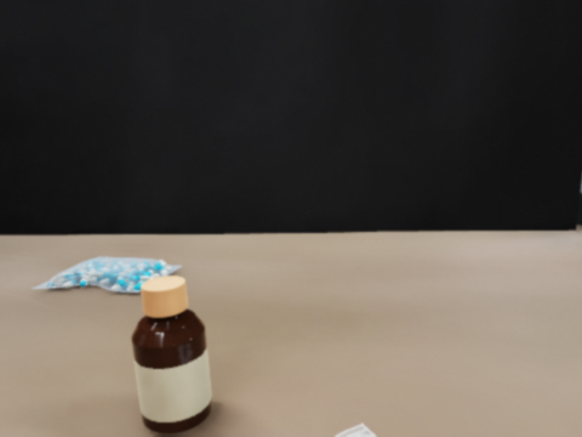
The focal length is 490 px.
depth at the spot at (467, 9): 64 centimeters.
distance camera to the spot at (506, 136): 66 centimeters.
distance from camera to the small brown bottle at (175, 367): 28 centimeters.
the spot at (352, 159) camera range: 71 centimeters.
front-most of the spot at (461, 243), the spot at (163, 171): The spot at (461, 243).
depth to the spot at (76, 397): 34 centimeters.
the spot at (352, 43) camera distance: 68 centimeters.
